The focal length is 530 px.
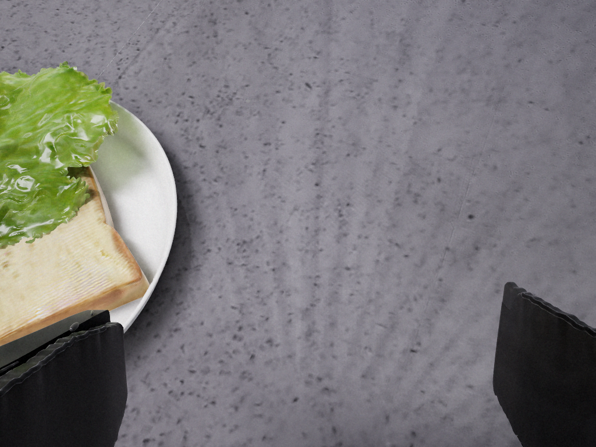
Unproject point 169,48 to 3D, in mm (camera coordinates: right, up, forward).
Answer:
(-82, 111, 339)

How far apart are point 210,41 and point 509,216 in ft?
0.691

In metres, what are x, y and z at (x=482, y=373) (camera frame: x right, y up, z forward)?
(0.081, -0.066, 0.234)

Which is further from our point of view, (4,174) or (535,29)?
(535,29)

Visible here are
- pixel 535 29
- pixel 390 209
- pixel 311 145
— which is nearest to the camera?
pixel 390 209

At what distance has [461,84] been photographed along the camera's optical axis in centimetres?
32.3

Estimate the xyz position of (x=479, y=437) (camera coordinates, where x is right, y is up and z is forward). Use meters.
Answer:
(0.075, -0.088, 0.221)

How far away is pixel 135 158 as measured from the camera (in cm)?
28.8

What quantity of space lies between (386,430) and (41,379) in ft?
0.570

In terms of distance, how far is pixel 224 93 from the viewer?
0.319m

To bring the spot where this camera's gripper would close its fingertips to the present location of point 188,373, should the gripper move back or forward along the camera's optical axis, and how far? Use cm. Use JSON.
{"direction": "forward", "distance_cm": 12.1}

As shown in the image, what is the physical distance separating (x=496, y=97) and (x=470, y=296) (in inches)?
5.22

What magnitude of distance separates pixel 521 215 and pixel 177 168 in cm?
18.3

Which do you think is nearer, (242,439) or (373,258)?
(242,439)

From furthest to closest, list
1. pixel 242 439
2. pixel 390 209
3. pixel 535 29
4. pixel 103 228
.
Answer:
pixel 535 29, pixel 390 209, pixel 103 228, pixel 242 439

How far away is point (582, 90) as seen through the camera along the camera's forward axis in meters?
0.321

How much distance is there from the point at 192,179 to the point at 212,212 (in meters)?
0.024

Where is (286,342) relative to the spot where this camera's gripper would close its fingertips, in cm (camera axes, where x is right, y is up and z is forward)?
(-0.7, -2.8, 12.8)

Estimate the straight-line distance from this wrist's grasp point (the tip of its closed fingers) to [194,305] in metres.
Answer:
0.147

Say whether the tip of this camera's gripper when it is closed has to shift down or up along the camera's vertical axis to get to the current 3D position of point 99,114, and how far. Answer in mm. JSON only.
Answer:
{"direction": "up", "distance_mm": 77}

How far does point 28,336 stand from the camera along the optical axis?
90 millimetres

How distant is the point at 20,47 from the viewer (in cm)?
33.9

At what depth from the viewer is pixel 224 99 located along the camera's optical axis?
31.7cm

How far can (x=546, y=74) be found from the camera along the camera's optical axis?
0.328 meters

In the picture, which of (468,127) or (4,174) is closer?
(4,174)

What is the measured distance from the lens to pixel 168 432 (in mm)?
222

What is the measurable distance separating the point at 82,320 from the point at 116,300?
145 mm
